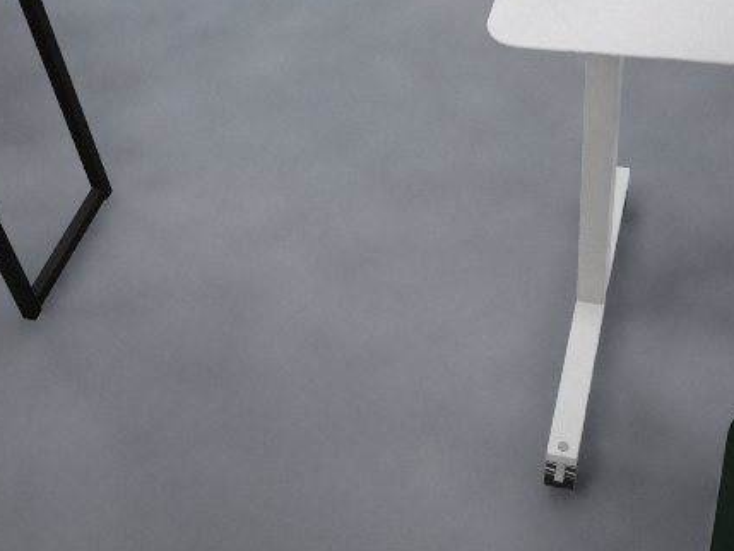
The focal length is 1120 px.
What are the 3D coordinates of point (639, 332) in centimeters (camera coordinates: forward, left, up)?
(182.5, -43.3, -9.0)

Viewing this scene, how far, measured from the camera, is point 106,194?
7.114 feet

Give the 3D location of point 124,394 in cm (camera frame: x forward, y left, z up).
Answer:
(185.1, 40.3, -19.7)

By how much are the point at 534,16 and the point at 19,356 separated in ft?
3.918

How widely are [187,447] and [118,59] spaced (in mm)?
1083

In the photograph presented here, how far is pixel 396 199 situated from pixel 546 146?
31.0 centimetres

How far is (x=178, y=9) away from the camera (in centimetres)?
259.3

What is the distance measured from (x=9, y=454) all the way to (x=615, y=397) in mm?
960

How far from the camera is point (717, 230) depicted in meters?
1.951

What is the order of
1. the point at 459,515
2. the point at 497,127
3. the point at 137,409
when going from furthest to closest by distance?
the point at 497,127, the point at 137,409, the point at 459,515

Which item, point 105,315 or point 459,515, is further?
point 105,315

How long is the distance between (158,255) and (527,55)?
0.879 m

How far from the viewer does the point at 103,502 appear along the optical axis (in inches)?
67.63

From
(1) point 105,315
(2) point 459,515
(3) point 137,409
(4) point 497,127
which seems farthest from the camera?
(4) point 497,127

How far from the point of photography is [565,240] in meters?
1.973

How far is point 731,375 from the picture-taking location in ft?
5.752

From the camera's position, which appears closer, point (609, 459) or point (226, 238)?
point (609, 459)

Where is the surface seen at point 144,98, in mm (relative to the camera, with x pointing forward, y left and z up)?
(2378, 481, 383)

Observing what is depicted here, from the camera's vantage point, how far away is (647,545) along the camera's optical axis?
158.5 cm

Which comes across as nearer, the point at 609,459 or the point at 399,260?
the point at 609,459

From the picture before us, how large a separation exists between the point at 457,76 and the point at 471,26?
0.173m

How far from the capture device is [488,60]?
2.331 m

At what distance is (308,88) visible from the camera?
7.670ft
